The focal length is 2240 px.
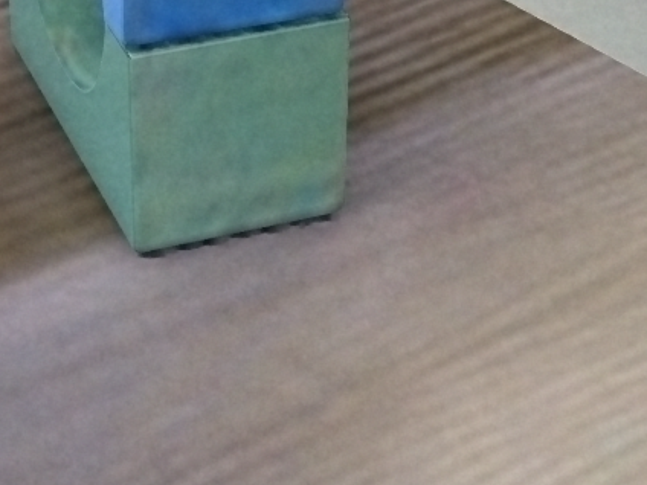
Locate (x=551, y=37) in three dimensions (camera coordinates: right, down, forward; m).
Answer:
(0.035, -0.032, 0.346)

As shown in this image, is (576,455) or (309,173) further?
(309,173)

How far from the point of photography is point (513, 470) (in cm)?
25.9

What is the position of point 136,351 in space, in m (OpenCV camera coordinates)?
(-0.023, 0.013, 0.275)

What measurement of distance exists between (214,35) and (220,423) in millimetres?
50

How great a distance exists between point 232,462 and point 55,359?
2.9 centimetres

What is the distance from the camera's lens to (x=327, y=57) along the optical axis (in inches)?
11.30

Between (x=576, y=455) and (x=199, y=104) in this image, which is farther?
(x=199, y=104)

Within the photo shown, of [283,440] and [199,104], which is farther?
[199,104]

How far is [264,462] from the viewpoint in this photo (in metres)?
0.258

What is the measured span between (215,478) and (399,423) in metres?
0.024

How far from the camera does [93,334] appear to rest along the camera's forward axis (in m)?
0.278

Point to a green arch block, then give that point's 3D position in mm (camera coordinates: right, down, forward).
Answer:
[212,163], at (-14, -10, 289)

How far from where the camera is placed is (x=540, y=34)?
0.347 m

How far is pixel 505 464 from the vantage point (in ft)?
0.851

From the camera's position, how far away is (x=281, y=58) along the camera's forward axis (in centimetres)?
28.4

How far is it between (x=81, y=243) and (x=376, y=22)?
75 millimetres

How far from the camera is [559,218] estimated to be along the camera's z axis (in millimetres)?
303
